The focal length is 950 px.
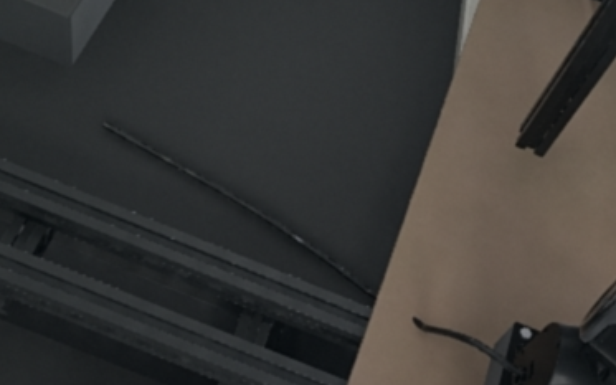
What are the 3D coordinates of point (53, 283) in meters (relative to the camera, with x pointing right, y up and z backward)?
(-0.205, -0.074, -0.768)

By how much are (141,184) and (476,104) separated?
1.111 ft

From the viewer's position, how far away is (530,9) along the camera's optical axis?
103.5 cm

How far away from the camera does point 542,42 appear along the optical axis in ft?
3.320

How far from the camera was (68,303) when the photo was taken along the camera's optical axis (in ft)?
2.481

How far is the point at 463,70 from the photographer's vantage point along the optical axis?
967 mm

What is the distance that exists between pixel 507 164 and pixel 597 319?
32.0 centimetres

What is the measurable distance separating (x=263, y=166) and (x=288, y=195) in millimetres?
38

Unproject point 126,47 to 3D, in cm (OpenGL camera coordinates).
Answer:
(-17.5, 13.9, -93.5)

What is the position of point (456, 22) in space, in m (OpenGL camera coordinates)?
(0.162, 0.184, -1.044)

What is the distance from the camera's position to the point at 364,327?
0.796 m

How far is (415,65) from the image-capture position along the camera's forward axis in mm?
999

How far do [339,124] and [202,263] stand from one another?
222 mm

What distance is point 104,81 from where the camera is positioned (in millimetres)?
908

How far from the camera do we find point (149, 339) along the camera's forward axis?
29.75 inches

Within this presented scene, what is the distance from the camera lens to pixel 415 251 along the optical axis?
0.840 metres
